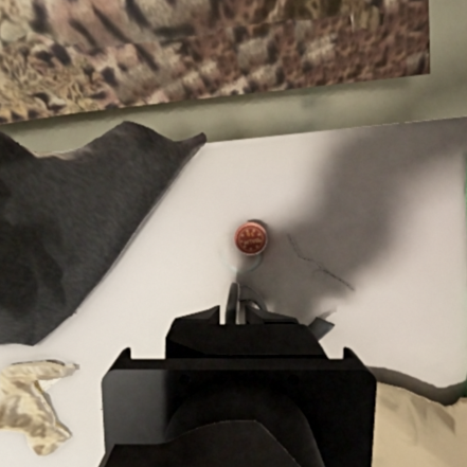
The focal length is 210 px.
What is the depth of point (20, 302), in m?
0.193
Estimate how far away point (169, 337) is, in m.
0.097
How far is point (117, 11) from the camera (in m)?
0.556
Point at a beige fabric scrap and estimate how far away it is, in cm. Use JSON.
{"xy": [25, 398], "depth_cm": 21.4}
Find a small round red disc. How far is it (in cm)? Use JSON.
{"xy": [253, 236], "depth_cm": 18.7}
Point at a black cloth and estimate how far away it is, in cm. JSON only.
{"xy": [17, 229], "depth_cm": 18.9}
